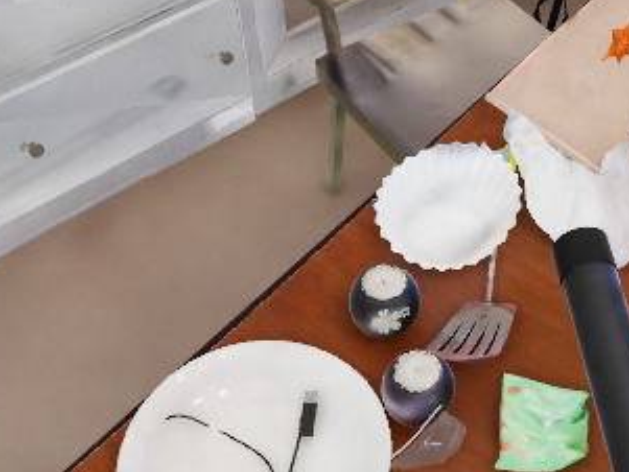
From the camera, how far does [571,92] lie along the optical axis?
1.068 metres

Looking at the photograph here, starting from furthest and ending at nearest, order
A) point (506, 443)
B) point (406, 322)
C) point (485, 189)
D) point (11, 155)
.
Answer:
1. point (11, 155)
2. point (485, 189)
3. point (406, 322)
4. point (506, 443)

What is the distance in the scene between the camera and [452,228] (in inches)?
36.99

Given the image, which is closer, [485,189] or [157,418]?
[157,418]

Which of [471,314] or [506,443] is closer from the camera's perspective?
[506,443]

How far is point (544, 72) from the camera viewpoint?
1.096m

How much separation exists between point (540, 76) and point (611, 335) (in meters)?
0.775

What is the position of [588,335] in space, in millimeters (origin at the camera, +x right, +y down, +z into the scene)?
(115, 42, 376)

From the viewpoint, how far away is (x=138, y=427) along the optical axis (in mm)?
789

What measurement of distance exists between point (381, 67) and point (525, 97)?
0.610m

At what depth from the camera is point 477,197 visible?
952mm

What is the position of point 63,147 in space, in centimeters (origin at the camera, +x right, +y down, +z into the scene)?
(-49.3, -17.7, 191.6)

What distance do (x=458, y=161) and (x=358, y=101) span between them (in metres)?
0.685

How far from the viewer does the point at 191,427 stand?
80.9 centimetres

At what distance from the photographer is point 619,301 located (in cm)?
38.1

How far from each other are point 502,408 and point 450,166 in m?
0.281

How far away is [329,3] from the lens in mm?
1663
